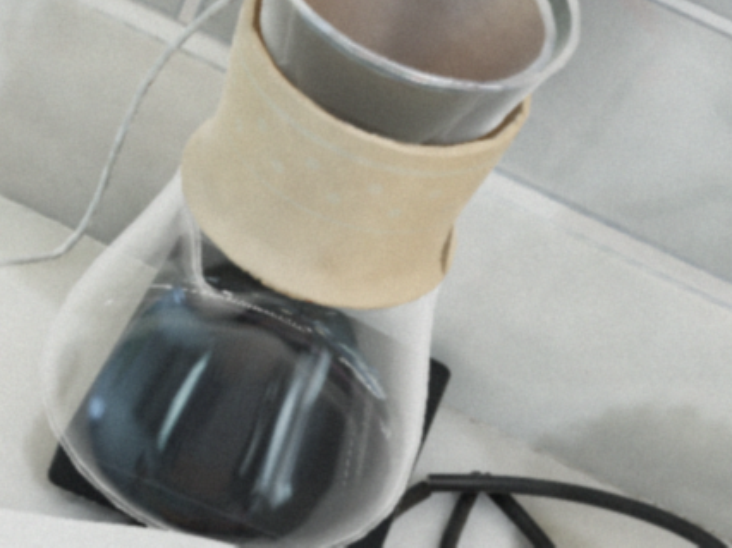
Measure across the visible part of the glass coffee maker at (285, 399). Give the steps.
True size ≈ 13.5 cm
Edges: (63, 302), (415, 457)
Size in the image = sqrt((415 - 63)^2 + (457 - 302)^2) = 385 px
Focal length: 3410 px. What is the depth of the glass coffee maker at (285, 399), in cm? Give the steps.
Depth = focal length * true size / size in the image = 3410 * 13.5 / 385 = 119.6 cm
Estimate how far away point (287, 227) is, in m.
1.117
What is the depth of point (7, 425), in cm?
123.7
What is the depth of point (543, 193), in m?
1.272
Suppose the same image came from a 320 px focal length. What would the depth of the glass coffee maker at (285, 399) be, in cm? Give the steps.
Depth = focal length * true size / size in the image = 320 * 13.5 / 385 = 11.2 cm
